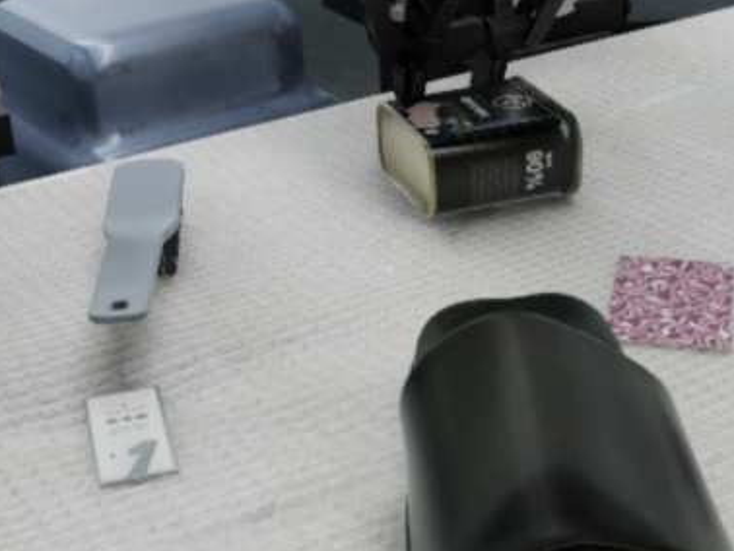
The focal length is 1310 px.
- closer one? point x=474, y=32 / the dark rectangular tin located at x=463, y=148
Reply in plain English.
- Point x=474, y=32 and the dark rectangular tin located at x=463, y=148 differ in depth, and the closer of them is the dark rectangular tin located at x=463, y=148.
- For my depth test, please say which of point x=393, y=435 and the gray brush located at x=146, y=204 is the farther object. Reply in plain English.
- Measured from the camera, the farther of point x=393, y=435 and the gray brush located at x=146, y=204 is the gray brush located at x=146, y=204.
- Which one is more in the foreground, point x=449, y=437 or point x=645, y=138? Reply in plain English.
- Of point x=645, y=138 and point x=449, y=437, the one nearer the lens is point x=449, y=437.
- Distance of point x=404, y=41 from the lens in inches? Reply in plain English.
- The distance from the camera to point x=404, y=41 is 30.7 inches.
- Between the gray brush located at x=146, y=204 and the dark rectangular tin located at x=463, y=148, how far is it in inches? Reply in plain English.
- The segment joining the dark rectangular tin located at x=463, y=148 and the gray brush located at x=146, y=204 has a length of 6.9 inches.
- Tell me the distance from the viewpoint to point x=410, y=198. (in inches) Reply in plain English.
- The depth at point x=410, y=198 is 30.0 inches.
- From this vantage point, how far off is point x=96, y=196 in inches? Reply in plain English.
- The range from the camera to point x=96, y=196 is 31.0 inches.
